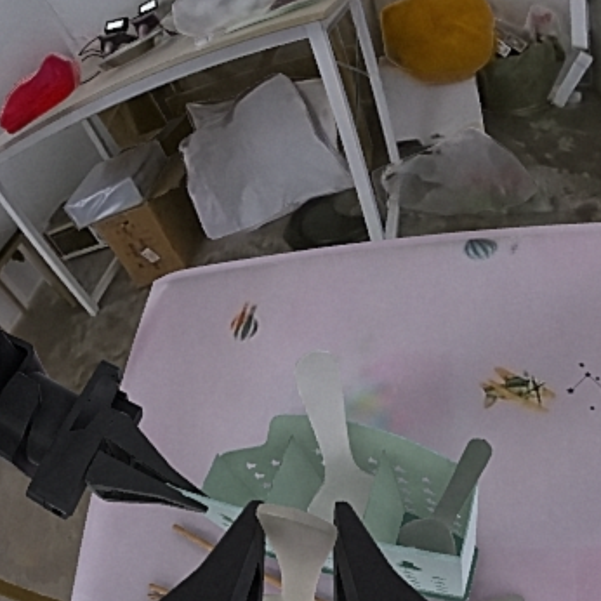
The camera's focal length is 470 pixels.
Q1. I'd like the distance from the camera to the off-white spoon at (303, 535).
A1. ~8.7cm

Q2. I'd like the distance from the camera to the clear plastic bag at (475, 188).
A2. ~130.3cm

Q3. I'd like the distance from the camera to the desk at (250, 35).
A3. ~77.5cm

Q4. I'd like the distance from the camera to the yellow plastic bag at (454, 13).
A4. ~141.4cm

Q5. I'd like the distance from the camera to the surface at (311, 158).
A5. ~152.1cm

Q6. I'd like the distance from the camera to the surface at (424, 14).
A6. ~144.8cm

